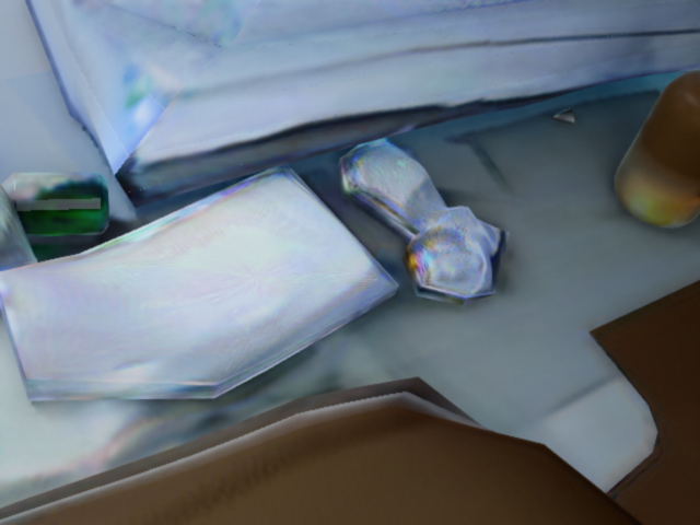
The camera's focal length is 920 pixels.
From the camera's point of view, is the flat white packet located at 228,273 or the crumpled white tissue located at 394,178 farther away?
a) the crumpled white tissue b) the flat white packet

a) the crumpled white tissue

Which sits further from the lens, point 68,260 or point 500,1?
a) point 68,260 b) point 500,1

b) point 500,1

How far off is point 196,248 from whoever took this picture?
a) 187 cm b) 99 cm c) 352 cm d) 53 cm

d) 53 cm

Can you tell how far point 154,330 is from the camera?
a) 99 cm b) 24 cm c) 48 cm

c) 48 cm

